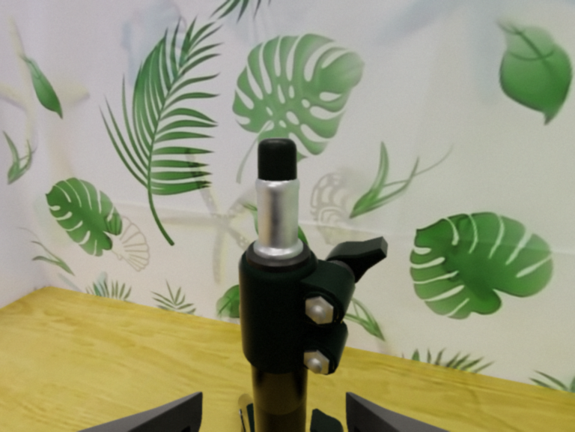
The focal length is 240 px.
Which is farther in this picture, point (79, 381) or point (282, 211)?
point (79, 381)

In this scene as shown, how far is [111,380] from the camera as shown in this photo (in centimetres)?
34.2

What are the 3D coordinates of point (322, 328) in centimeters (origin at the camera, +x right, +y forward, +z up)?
(1.1, 7.9, -3.7)

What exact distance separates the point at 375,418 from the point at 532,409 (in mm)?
396

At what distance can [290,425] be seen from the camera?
0.303 ft

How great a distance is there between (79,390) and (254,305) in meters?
0.429

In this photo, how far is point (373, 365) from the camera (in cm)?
36.2

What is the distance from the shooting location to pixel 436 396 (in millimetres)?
320

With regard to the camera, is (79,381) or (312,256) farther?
(79,381)

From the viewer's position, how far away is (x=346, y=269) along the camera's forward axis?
0.254ft

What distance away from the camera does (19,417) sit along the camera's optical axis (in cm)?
29.9

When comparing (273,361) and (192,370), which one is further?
(192,370)

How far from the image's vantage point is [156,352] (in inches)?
15.15

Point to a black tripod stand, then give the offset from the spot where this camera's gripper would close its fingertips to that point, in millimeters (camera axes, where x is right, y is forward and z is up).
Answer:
(294, 286), offset (9, -49, 72)

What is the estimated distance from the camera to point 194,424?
10.8 cm

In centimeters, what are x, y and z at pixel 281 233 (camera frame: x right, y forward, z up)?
(-0.2, 7.1, -0.5)

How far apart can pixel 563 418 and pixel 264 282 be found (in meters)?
0.467

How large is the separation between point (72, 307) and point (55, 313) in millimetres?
27
